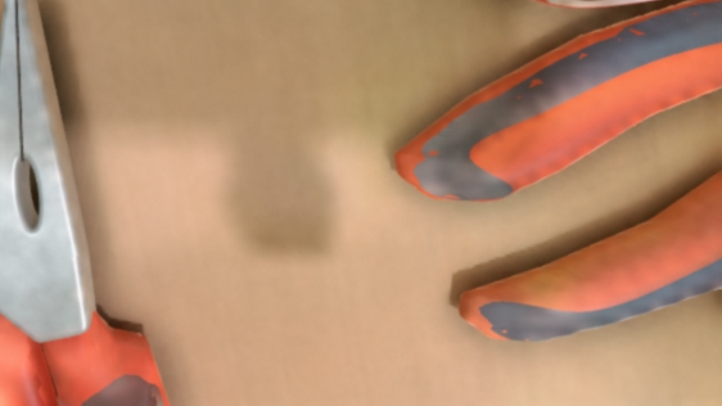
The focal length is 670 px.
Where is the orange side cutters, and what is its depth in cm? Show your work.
Location: (522, 139)
Edge pixels: (544, 55), (593, 150)
Size in the image = √((593 − 544)² + (150 − 55)²) = 107 px
True size ≈ 2.2 cm
Distance from the camera = focal length × true size / size in the image = 670 × 2.2 / 107 = 13.8 cm
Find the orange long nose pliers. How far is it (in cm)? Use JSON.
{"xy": [55, 242], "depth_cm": 13.5}
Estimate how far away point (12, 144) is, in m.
0.13
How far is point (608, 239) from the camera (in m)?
0.15
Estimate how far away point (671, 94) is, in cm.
13.4
